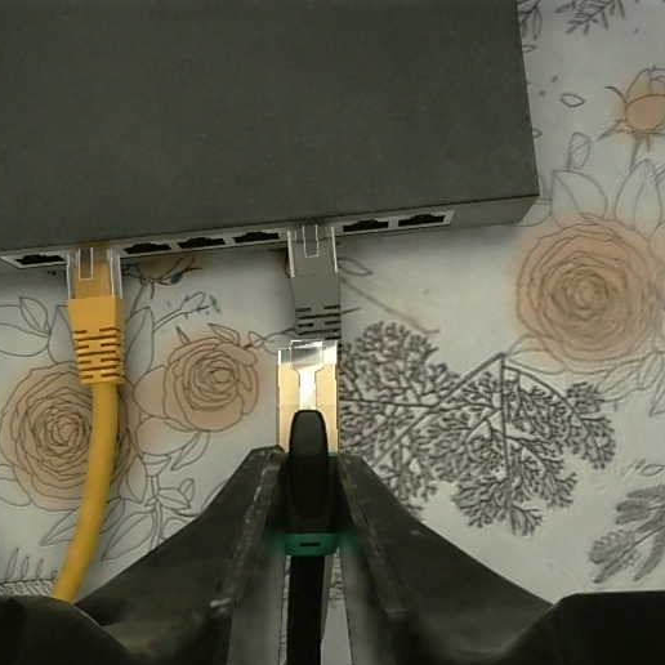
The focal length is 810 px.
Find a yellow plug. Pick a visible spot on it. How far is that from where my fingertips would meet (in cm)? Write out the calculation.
Where the fingertips would meet: at (308, 435), depth ≈ 14.6 cm
Yellow plug: at (93, 300), depth ≈ 20.8 cm
Forward = object depth − fingertip depth = 20.8 − 14.6 = 6.2 cm
Right of the fingertips ≈ -5.6 cm
Down from the fingertips ≈ -3.0 cm
Distance = √(forward² + right² + down²) = √(6.2² + (-5.6)² + (-3.0)²) = 8.9 cm
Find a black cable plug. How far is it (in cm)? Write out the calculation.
Position in the image: (307, 441)
Edge pixels: (308, 339), (308, 555)
Size in pixels = 555 − 339 = 216 px
True size ≈ 3.9 cm
Distance = focal length × true size / size in pixels = 810 × 3.9 / 216 = 14.6 cm
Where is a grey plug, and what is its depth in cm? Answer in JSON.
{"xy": [306, 259], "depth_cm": 20.7}
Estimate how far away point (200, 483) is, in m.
0.221
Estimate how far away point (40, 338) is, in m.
0.227
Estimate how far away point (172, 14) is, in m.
0.207
